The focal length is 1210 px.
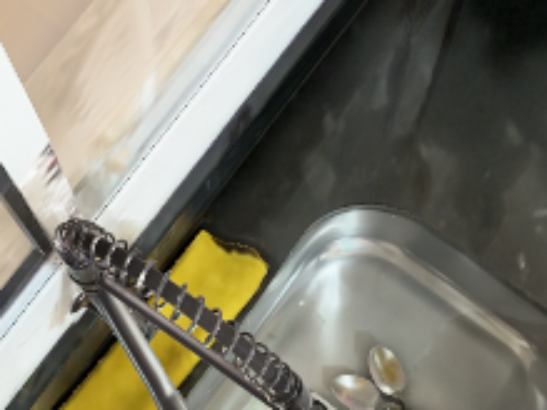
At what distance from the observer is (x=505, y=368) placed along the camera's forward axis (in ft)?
4.762

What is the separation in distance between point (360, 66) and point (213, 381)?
394 millimetres

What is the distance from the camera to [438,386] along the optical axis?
144.8 cm

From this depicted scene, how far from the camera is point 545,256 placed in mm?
1331

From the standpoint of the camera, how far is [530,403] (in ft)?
4.686

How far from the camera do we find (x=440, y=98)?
1.371 m

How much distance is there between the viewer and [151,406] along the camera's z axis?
126.4 centimetres

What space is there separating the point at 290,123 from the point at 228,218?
0.130 metres

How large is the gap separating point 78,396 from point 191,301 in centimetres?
55.7

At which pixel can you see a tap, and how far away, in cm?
[101, 288], 98.6 cm

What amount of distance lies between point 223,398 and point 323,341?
140mm

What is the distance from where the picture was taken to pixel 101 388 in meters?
1.263

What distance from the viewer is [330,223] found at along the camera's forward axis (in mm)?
1379

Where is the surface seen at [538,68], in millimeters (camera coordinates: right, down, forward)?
(298, -153, 1383)

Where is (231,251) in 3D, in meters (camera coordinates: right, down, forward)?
(-0.046, 0.050, 1.306)
